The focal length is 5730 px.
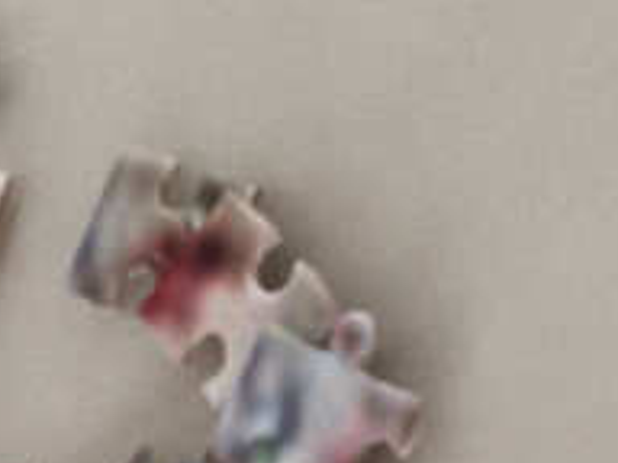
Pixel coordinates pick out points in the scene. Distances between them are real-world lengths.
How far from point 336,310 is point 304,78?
2.8 cm

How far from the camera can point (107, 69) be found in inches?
21.70

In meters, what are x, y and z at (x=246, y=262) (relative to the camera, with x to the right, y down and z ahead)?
(-0.006, 0.003, 0.521)

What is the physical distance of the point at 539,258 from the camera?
1.652 ft

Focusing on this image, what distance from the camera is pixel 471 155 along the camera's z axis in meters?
0.514

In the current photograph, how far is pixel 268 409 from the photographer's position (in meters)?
0.512

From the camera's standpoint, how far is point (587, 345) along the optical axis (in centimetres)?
49.6

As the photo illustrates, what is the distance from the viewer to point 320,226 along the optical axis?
1.718 ft

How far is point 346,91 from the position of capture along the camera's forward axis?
528 mm

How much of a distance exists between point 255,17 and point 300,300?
3.6 centimetres

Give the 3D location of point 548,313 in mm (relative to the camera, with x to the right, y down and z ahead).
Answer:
(21, 7, 500)

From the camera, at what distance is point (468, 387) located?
504 mm

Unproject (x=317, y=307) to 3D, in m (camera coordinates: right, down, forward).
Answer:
(0.001, 0.007, 0.515)

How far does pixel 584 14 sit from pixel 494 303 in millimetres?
28

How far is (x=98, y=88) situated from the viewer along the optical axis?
0.551m
